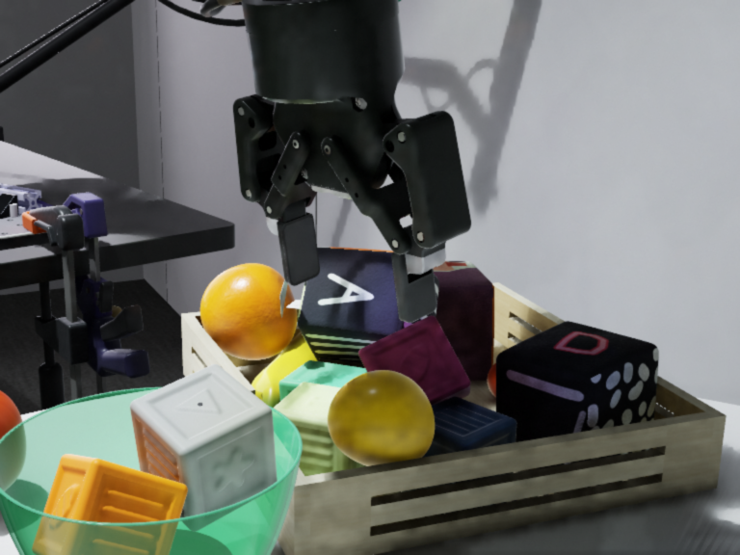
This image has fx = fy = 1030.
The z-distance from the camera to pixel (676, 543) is 59.2 centimeters.
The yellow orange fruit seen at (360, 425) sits 56.1 centimeters from the camera.
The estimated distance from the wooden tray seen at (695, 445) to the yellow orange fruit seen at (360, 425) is 22.2 centimeters.
